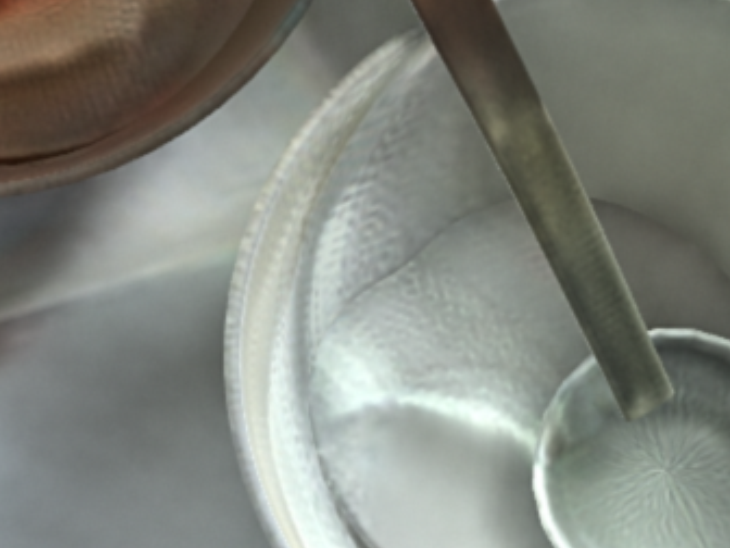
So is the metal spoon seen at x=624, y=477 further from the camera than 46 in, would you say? no
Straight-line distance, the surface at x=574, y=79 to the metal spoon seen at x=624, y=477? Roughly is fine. 3 in
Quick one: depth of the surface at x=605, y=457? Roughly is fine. 26 in
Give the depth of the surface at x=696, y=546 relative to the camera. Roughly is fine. 26 in
